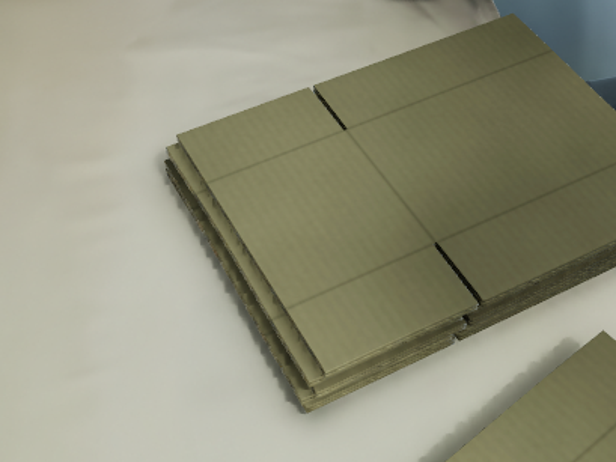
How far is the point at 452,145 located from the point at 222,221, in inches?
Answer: 6.2 inches.
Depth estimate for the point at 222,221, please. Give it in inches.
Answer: 23.5 inches.
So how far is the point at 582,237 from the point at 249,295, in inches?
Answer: 8.1 inches.
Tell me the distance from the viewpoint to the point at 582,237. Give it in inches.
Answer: 22.4 inches.
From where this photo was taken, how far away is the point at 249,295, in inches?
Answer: 22.7 inches.
